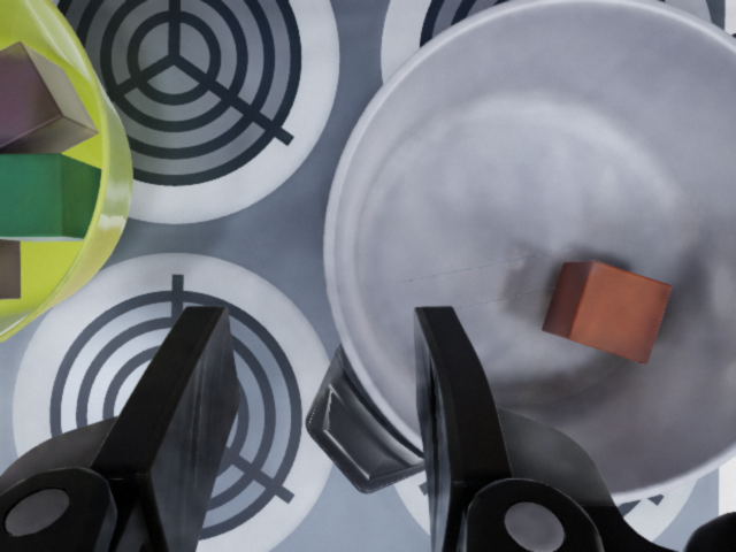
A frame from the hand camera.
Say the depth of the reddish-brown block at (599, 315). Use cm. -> 15.5 cm
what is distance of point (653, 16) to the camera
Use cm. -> 12.5 cm
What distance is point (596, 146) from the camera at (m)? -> 0.180 m
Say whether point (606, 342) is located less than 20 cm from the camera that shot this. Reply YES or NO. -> YES
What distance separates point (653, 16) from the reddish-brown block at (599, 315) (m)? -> 0.081 m
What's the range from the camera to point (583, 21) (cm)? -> 13.1 cm
